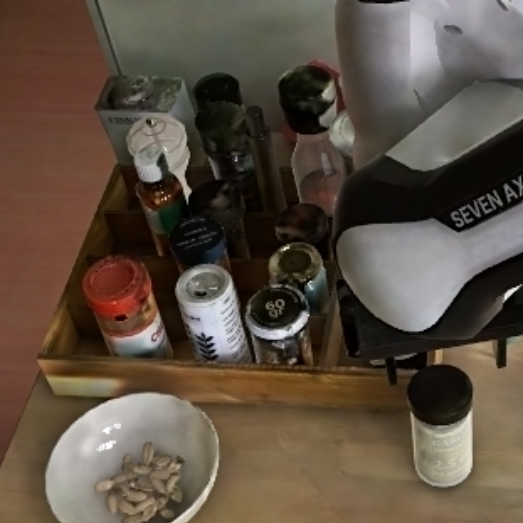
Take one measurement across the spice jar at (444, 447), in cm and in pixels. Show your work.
Physical size ≈ 4.8 cm
Edges: (413, 449), (472, 447)
Apparent size = √((472 − 413)² + (449 − 447)²) = 59 px
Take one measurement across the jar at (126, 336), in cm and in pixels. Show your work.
Physical size ≈ 5.2 cm
Edges: (106, 344), (163, 324)
Apparent size = √((163 − 106)² + (344 − 324)²) = 60 px
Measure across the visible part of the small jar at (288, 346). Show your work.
Physical size ≈ 5.1 cm
Edges: (254, 353), (310, 342)
Apparent size = √((310 − 254)² + (353 − 342)²) = 57 px
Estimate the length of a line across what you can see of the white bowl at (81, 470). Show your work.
Physical size ≈ 14.2 cm
Edges: (45, 469), (216, 469)
Apparent size = 216 − 45 = 171 px
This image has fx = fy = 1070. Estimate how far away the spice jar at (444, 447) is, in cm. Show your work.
Distance = focal length × physical size / apparent size = 1070 × 4.8 / 59 = 87.1 cm
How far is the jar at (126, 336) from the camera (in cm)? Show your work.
Distance = focal length × physical size / apparent size = 1070 × 5.2 / 60 = 92.7 cm
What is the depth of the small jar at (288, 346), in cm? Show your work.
Distance = focal length × physical size / apparent size = 1070 × 5.1 / 57 = 95.7 cm
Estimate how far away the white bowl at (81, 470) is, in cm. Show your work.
Distance = focal length × physical size / apparent size = 1070 × 14.2 / 171 = 88.9 cm
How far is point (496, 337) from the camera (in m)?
0.636
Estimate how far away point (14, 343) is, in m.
2.236
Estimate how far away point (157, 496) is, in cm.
91.1
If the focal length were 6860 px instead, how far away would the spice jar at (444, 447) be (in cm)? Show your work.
Distance = focal length × physical size / apparent size = 6860 × 4.8 / 59 = 558.1 cm
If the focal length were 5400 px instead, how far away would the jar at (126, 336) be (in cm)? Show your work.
Distance = focal length × physical size / apparent size = 5400 × 5.2 / 60 = 468.0 cm
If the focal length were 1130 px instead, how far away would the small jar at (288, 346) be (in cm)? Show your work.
Distance = focal length × physical size / apparent size = 1130 × 5.1 / 57 = 101.1 cm
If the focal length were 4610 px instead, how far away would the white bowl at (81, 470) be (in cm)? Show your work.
Distance = focal length × physical size / apparent size = 4610 × 14.2 / 171 = 382.8 cm
